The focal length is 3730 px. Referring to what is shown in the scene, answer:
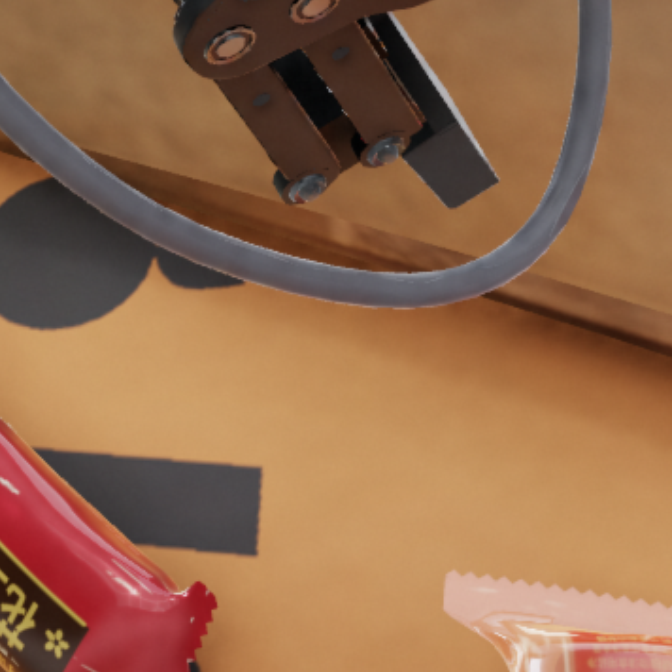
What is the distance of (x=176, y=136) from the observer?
577mm

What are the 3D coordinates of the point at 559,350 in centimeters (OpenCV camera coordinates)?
(3.5, 0.2, 58.5)

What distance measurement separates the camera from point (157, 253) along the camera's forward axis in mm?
606

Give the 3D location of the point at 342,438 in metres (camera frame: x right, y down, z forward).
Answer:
(0.001, 0.016, 0.578)

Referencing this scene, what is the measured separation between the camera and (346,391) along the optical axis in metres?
0.584

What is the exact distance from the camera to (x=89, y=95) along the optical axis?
1.901 feet

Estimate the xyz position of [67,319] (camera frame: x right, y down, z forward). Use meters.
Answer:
(-0.043, -0.003, 0.599)

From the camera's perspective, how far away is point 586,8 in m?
0.324

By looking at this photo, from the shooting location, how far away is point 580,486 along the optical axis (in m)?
0.567

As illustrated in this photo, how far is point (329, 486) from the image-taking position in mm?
572

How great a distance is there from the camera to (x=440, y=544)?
56.3cm

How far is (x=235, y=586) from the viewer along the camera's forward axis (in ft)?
1.840
